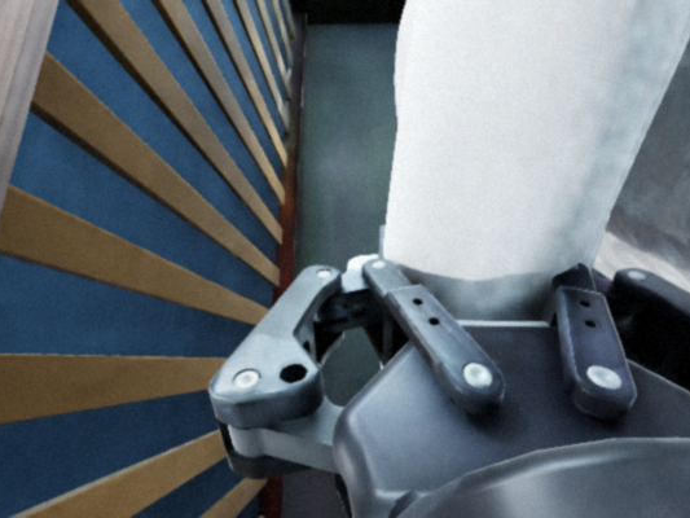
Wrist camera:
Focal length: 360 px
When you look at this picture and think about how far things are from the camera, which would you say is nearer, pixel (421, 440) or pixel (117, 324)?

pixel (421, 440)

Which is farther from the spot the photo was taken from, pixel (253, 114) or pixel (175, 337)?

pixel (253, 114)

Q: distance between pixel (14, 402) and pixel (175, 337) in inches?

11.7

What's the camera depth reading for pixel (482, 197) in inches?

4.1

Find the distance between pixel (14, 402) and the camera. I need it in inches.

14.3

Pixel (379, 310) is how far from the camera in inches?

4.9

